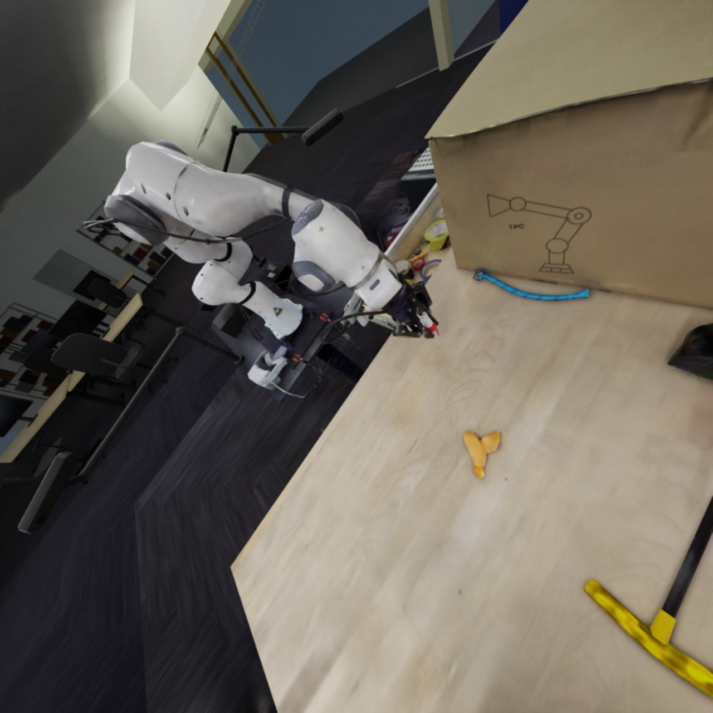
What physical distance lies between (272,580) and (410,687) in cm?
33.0

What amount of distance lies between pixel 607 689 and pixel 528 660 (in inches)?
3.13

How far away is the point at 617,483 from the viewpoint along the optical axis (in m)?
0.356

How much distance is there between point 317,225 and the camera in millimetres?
354

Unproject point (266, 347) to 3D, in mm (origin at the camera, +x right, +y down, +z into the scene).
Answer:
(-442, -42, 1170)

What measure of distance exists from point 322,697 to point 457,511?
396 millimetres

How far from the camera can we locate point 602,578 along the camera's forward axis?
0.326 meters

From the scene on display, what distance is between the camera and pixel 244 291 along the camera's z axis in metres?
0.857

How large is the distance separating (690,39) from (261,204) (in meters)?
0.578

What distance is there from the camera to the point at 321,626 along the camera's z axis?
0.463m

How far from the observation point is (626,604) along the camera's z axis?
1.009 ft

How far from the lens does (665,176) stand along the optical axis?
299 millimetres

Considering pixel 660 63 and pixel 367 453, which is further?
pixel 367 453

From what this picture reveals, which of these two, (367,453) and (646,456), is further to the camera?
(367,453)

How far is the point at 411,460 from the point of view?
514 mm

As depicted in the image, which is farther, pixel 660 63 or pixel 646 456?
pixel 646 456

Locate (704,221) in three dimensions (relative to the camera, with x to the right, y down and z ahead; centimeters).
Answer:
(45.6, -17.6, 31.2)
